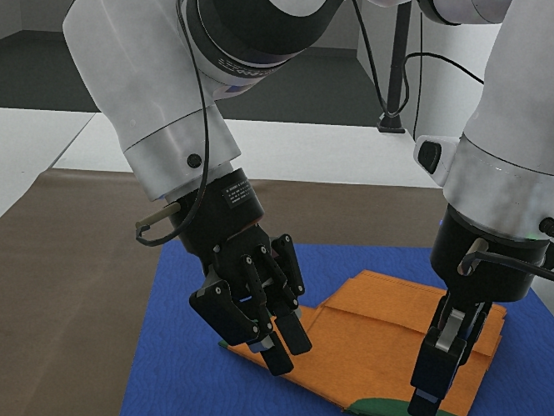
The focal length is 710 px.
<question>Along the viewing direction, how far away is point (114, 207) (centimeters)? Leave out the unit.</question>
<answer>125.4</answer>
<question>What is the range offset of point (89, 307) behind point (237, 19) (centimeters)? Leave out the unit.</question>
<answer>39.6</answer>
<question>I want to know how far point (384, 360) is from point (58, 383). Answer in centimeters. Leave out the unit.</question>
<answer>35.8</answer>
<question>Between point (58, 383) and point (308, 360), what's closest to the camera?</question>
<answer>point (308, 360)</answer>
